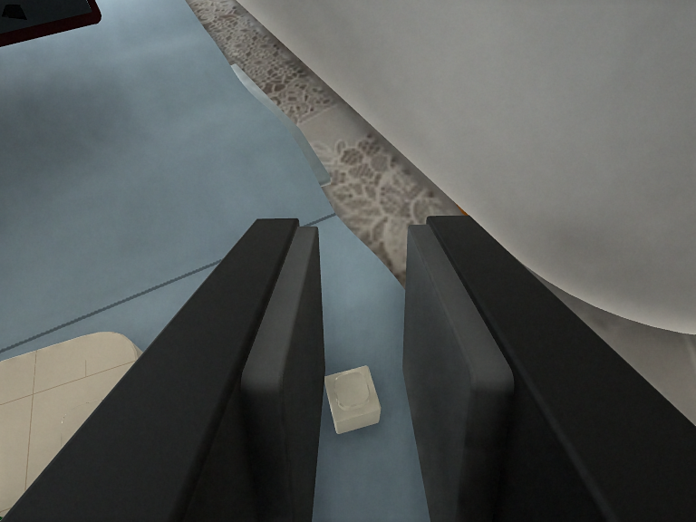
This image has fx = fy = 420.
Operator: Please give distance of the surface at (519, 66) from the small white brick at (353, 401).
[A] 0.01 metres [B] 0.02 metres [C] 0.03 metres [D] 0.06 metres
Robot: D
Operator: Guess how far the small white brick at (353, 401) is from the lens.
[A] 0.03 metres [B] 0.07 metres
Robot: B
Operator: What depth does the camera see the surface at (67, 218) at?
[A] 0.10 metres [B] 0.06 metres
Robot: A
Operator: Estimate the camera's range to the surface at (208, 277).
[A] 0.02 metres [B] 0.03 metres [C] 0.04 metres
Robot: C
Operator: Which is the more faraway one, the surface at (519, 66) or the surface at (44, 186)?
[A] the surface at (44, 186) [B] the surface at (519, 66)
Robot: A
